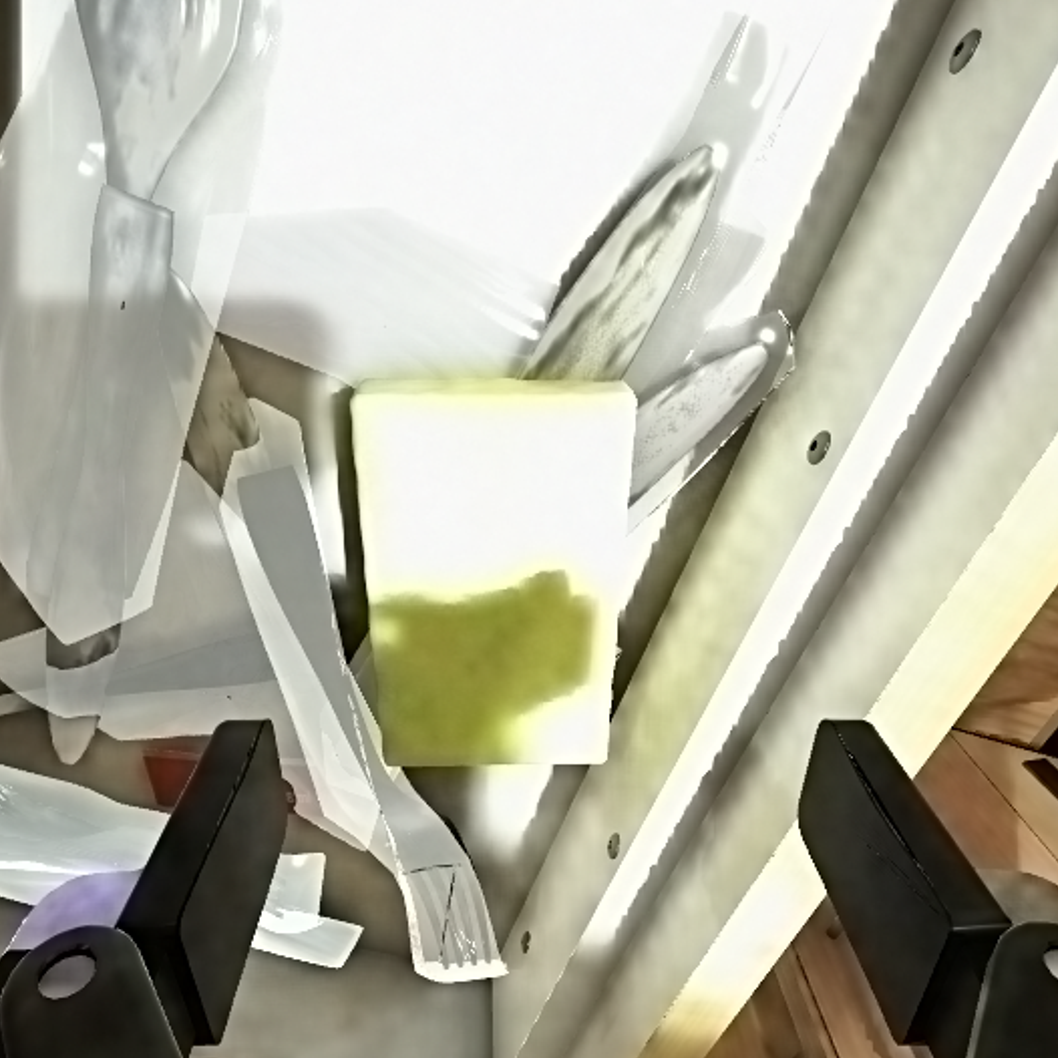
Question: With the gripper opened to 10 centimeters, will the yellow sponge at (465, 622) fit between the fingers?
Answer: Yep.

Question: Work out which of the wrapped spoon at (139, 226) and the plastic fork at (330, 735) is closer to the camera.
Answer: wrapped spoon

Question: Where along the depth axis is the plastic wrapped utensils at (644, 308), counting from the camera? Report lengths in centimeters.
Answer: 18.2

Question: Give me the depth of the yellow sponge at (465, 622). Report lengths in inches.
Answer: 8.2

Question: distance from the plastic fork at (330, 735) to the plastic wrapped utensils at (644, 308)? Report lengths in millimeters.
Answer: 148

